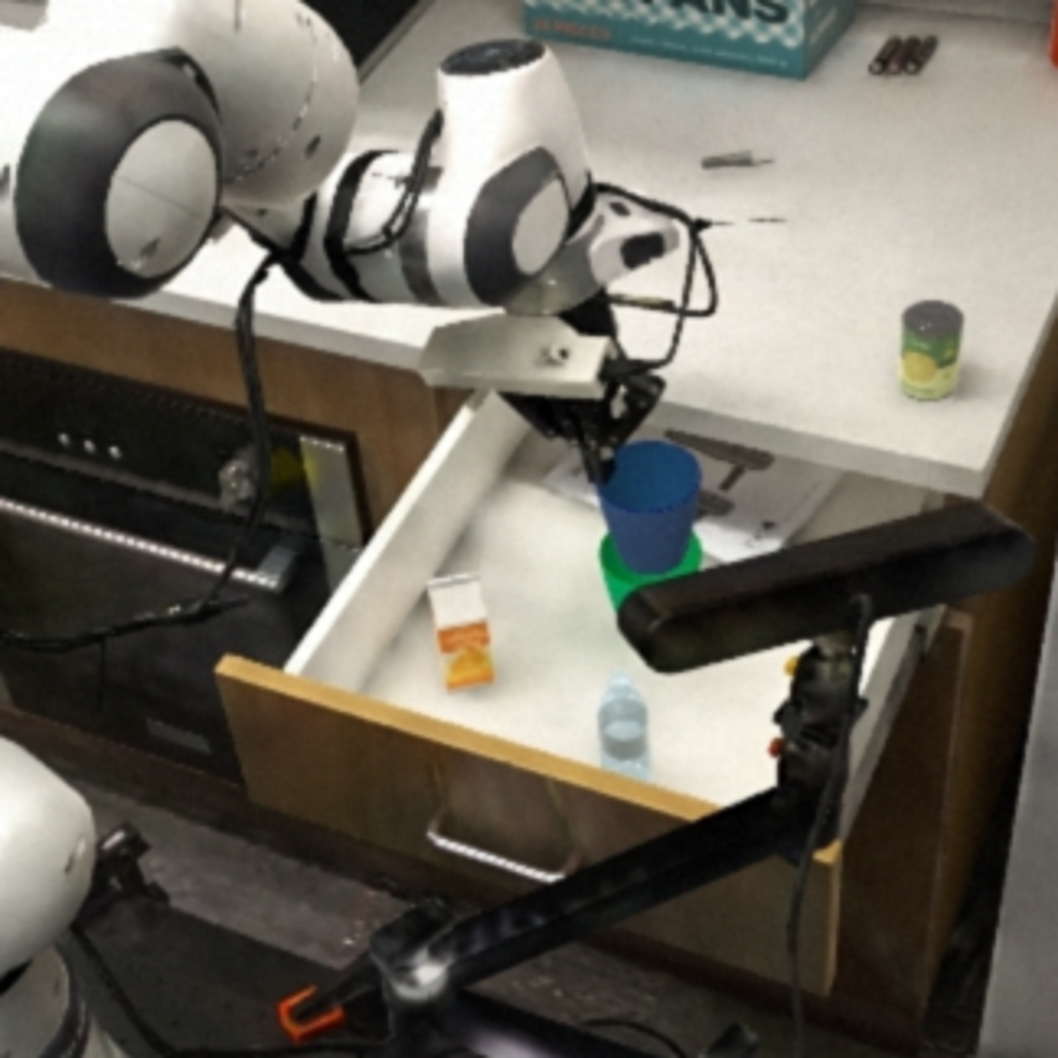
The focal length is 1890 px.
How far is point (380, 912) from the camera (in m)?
2.197
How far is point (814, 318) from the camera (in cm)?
149.3
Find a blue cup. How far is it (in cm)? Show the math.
Pixel: (644, 537)
Opposite edges: (648, 440), (648, 574)
Size in pixels = 574 - 440 = 134 px
Actual size ≈ 10.1 cm
Depth = focal length · actual size / size in pixels = 1890 · 10.1 / 134 = 142.5 cm
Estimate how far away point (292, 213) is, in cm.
116.5
